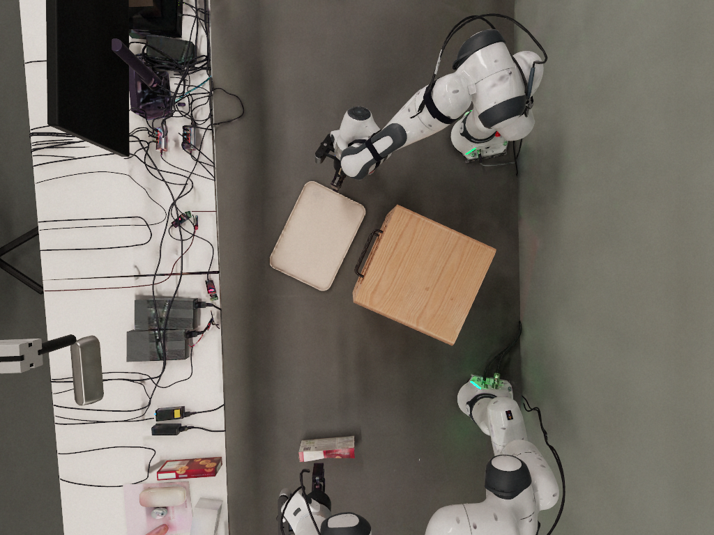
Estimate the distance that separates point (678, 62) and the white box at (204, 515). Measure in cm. 203
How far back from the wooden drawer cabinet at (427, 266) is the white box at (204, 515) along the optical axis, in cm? 31
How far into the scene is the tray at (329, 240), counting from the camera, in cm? 156
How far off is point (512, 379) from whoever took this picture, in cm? 160
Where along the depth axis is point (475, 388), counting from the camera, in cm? 151
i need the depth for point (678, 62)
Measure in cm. 81
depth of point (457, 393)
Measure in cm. 160
